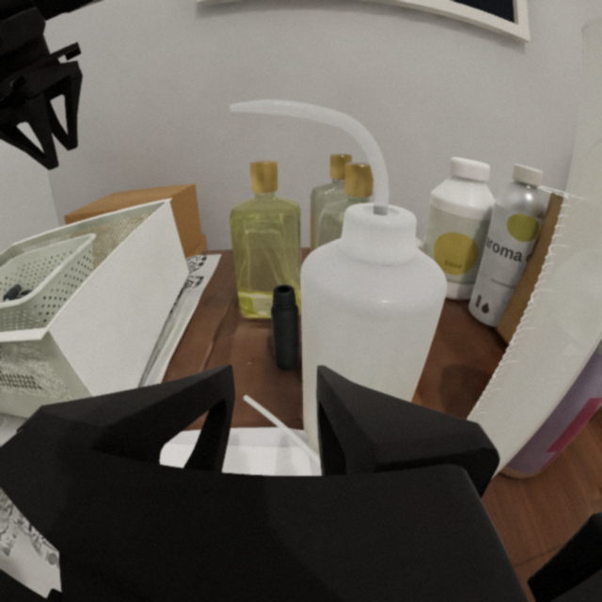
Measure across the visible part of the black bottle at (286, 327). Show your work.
True size ≈ 2.3 cm
Endpoints: (272, 327), (298, 327)
Apparent size = 298 − 272 = 26 px
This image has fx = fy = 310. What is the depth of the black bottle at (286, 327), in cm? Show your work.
Depth = focal length × true size ÷ apparent size = 310 × 2.3 ÷ 26 = 27.4 cm
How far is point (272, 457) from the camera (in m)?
0.199
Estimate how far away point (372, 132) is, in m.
0.846
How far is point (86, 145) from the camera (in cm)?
80.8
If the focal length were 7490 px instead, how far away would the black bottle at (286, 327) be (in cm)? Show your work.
Depth = focal length × true size ÷ apparent size = 7490 × 2.3 ÷ 26 = 662.6 cm
